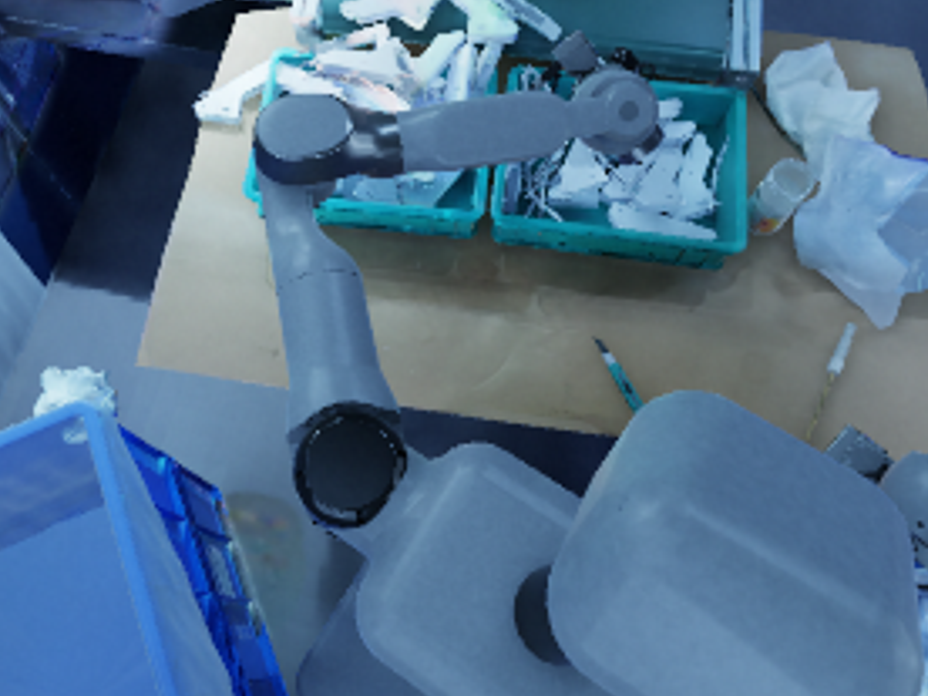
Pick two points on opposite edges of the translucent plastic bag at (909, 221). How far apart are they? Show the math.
Actual size ≈ 22.9 cm
Edges: (888, 325), (922, 158)
Size in pixels = √((922 - 888)² + (325 - 158)²) = 170 px
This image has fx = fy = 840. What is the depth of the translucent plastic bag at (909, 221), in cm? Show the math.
Depth = focal length · actual size / size in pixels = 840 · 22.9 / 170 = 113.2 cm
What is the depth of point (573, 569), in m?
0.390
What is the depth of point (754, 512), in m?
0.367
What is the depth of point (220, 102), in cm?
132.3
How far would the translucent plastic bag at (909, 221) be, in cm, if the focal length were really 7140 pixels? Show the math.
Depth = focal length · actual size / size in pixels = 7140 · 22.9 / 170 = 961.8 cm
